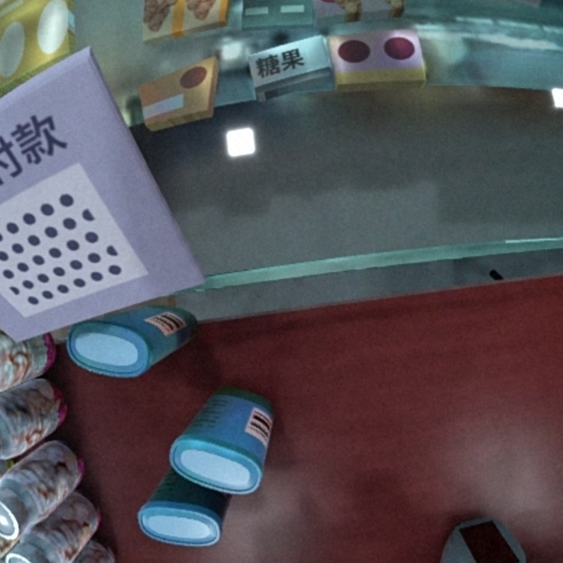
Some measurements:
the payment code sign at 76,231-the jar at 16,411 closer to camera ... payment code sign
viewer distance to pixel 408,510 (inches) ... 9.0
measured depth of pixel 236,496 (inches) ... 9.3
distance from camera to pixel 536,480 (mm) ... 221
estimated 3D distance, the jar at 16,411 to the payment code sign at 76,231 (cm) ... 14.5
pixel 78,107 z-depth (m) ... 0.087
